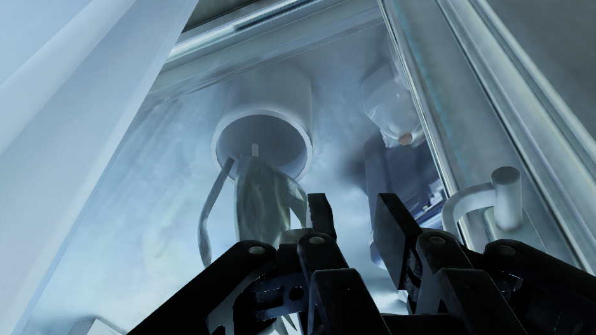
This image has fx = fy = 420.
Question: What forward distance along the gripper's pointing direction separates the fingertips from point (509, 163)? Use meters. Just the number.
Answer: 0.232

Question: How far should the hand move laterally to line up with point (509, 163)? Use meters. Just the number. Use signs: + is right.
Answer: 0.200

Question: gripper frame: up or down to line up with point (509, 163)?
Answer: down

